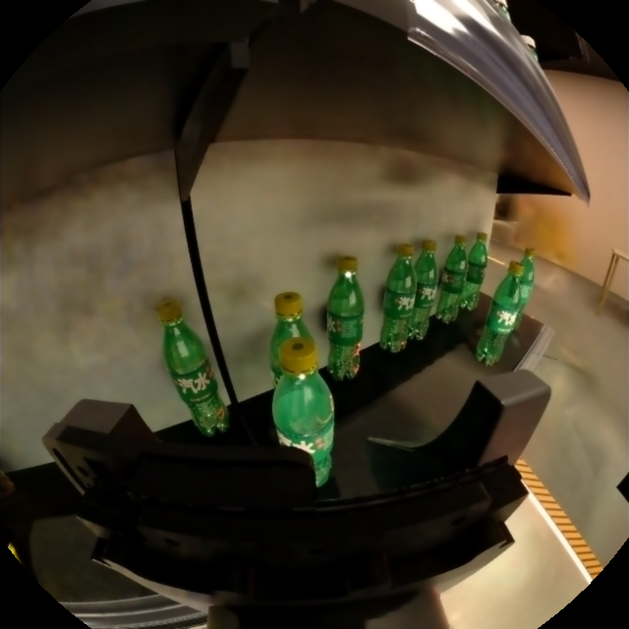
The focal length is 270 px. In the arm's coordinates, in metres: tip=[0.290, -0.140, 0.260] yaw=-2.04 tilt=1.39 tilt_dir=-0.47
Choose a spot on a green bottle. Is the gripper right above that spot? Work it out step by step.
Green bottle: pixel (304, 424)
Spot straight below the gripper: (316, 528)
Gap right in the picture ~ -0.003 m
Gap up in the picture ~ 0.056 m
Picture right, in the arm's axes = (cos(yaw), sin(yaw)) = (cos(-2.04), sin(-2.04)) = (-0.452, -0.892)
Picture up, in the arm's axes = (-sin(yaw), cos(yaw)) = (0.892, -0.452)
Move = gap right * picture right + gap up * picture up = -0.003 * (-0.452, -0.892) + 0.056 * (0.892, -0.452) = (0.051, -0.023) m
Target = tip + move = (0.290, -0.140) + (0.051, -0.023) = (0.341, -0.163) m
Distance to move = sqrt(0.051**2 + (-0.023)**2) = 0.056 m
Lined up (within 0.02 m)? 0.056 >= 0.02, so no
